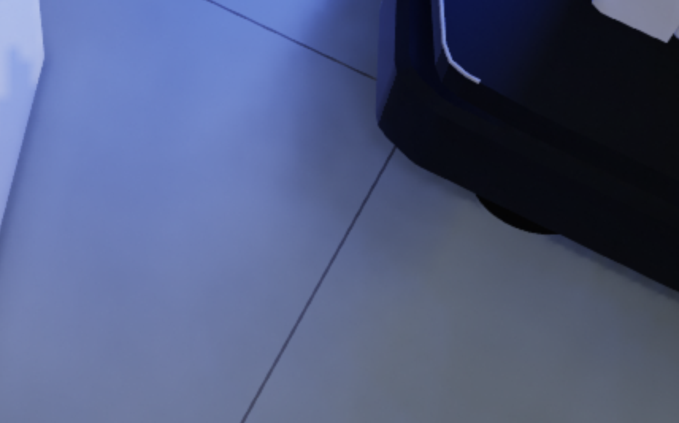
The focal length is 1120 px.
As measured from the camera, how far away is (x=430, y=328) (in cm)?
86.6

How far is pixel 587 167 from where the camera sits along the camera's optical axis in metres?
0.820

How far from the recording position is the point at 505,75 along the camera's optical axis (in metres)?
0.816

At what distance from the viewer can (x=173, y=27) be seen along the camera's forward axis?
968 millimetres

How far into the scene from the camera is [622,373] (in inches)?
34.50

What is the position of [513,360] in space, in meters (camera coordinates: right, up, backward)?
(0.131, -0.114, -0.865)

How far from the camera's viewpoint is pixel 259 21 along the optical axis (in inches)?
38.86

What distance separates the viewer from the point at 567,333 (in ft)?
2.904

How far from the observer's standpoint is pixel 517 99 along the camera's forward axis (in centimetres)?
80.7

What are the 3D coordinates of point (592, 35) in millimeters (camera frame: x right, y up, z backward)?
(181, 126, -848)

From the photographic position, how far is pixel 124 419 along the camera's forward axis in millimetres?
786

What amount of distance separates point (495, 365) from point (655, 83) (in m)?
0.234

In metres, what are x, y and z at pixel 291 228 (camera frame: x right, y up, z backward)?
(-0.039, -0.014, -0.889)

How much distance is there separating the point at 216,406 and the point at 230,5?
1.219 feet
